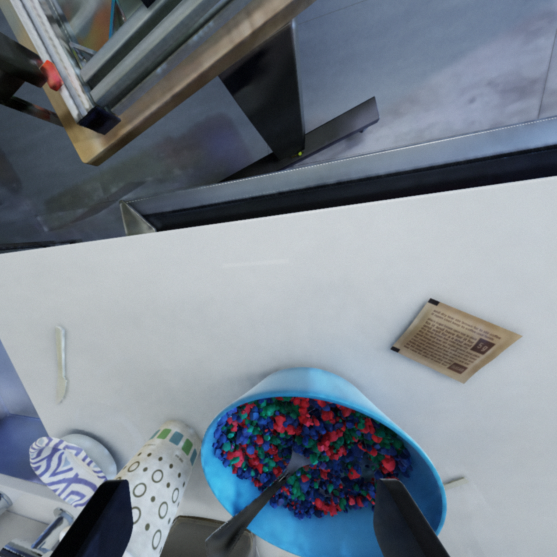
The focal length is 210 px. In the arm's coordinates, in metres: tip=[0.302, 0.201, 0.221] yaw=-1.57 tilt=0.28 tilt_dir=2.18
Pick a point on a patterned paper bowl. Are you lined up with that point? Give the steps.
Patterned paper bowl: pixel (80, 458)
Going straight down, the gripper lands at: (287, 323)
Offset right in the image ≈ -0.266 m
Offset up in the image ≈ -0.214 m
Image right, in the arm's axes = (cos(yaw), sin(yaw)) = (cos(-1.57), sin(-1.57)) = (0.001, -1.000)
Image up, in the arm's axes = (-sin(yaw), cos(yaw)) = (1.000, 0.001)
Move = offset right · image right + offset up · image up = -0.266 · (0.001, -1.000) + (-0.214) · (1.000, 0.001) = (-0.214, 0.266) m
Target = tip + move = (0.302, 0.201) + (-0.214, 0.266) = (0.088, 0.467) m
Length of the move = √((-0.214)² + 0.266²) = 0.341 m
Lined up (within 0.02 m)? 0.341 ≥ 0.02, so no
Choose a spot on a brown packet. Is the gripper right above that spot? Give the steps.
Brown packet: pixel (448, 338)
Going straight down, the gripper lands at: (287, 323)
Offset right in the image ≈ 0.121 m
Offset up in the image ≈ 0.004 m
Image right, in the arm's axes = (cos(yaw), sin(yaw)) = (cos(-1.57), sin(-1.57)) = (0.001, -1.000)
Image up, in the arm's axes = (-sin(yaw), cos(yaw)) = (1.000, 0.001)
Move = offset right · image right + offset up · image up = 0.121 · (0.001, -1.000) + 0.004 · (1.000, 0.001) = (0.004, -0.121) m
Target = tip + move = (0.302, 0.201) + (0.004, -0.121) = (0.306, 0.080) m
Length of the move = √(0.004² + (-0.121)²) = 0.121 m
Lined up (within 0.02 m)? 0.121 ≥ 0.02, so no
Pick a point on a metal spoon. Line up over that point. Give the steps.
Metal spoon: pixel (228, 536)
Going straight down, the gripper lands at: (287, 323)
Offset right in the image ≈ -0.038 m
Offset up in the image ≈ -0.178 m
Image right, in the arm's axes = (cos(yaw), sin(yaw)) = (cos(-1.57), sin(-1.57)) = (0.001, -1.000)
Image up, in the arm's axes = (-sin(yaw), cos(yaw)) = (1.000, 0.001)
Move = offset right · image right + offset up · image up = -0.038 · (0.001, -1.000) + (-0.178) · (1.000, 0.001) = (-0.178, 0.038) m
Target = tip + move = (0.302, 0.201) + (-0.178, 0.038) = (0.124, 0.239) m
Length of the move = √((-0.178)² + 0.038²) = 0.182 m
Already lined up (within 0.02 m)? 0.182 ≥ 0.02, so no
